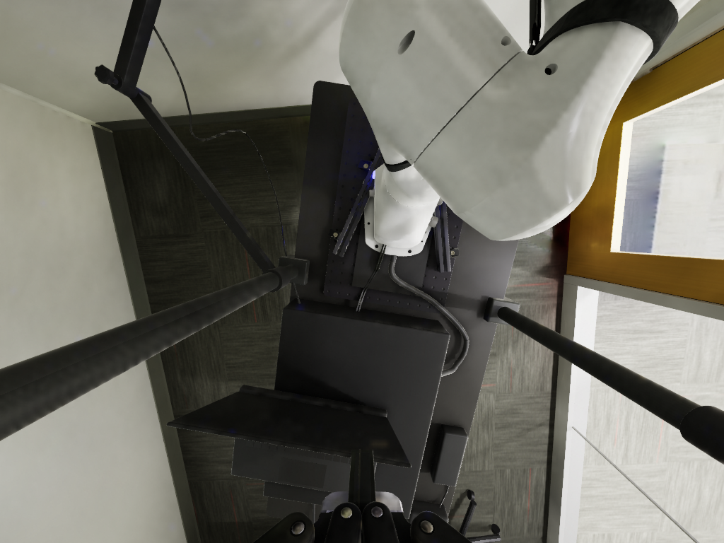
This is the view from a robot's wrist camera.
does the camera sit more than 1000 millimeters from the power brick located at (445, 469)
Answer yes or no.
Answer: No.
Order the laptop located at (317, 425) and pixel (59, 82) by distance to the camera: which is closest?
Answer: laptop located at (317, 425)
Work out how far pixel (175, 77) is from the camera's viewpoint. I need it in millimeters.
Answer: 978
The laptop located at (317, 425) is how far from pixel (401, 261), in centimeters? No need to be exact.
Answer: 37
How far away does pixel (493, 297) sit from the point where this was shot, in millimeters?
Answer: 586
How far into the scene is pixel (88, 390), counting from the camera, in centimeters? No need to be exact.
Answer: 14
